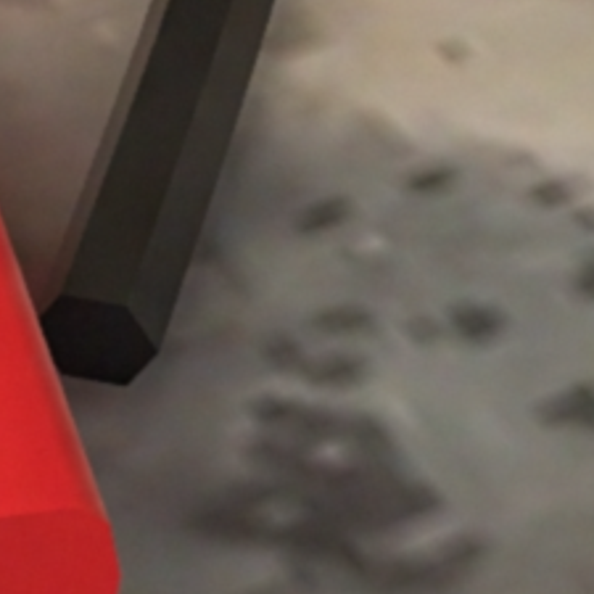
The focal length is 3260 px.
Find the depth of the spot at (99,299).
about 33.5 cm

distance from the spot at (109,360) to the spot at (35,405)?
about 3.4 cm

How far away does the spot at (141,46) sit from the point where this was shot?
about 36.9 cm

